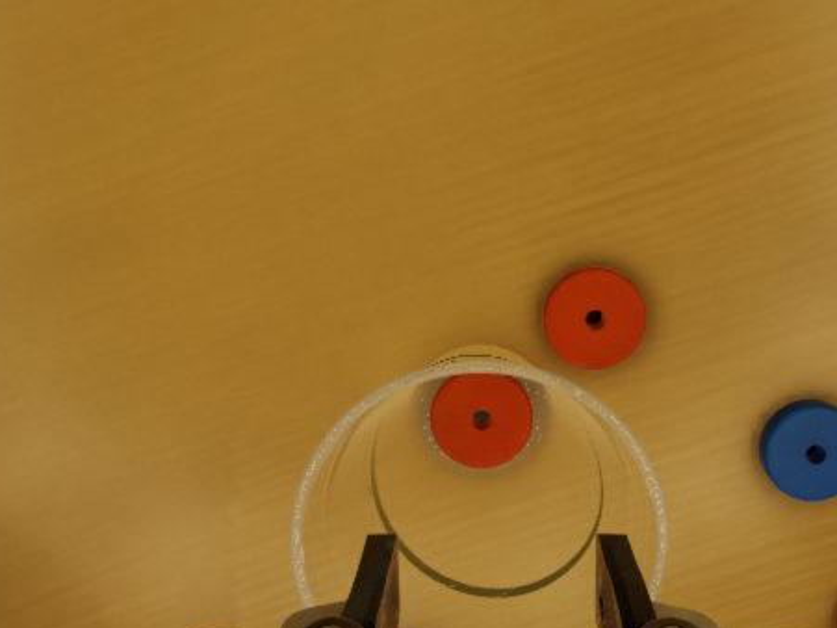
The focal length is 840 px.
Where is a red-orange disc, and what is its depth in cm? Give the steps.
Position in the image: (581, 287)
Opposite edges: (541, 317), (645, 317)
Apparent size = 645 - 541 = 104 px
Real size ~ 3.8 cm
Distance from the camera = focal length * real size / apparent size = 840 * 3.8 / 104 = 30.7 cm
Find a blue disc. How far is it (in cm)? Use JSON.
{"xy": [774, 450], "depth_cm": 31.1}
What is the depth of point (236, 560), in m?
0.325
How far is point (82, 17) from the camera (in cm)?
29.9
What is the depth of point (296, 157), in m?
0.306
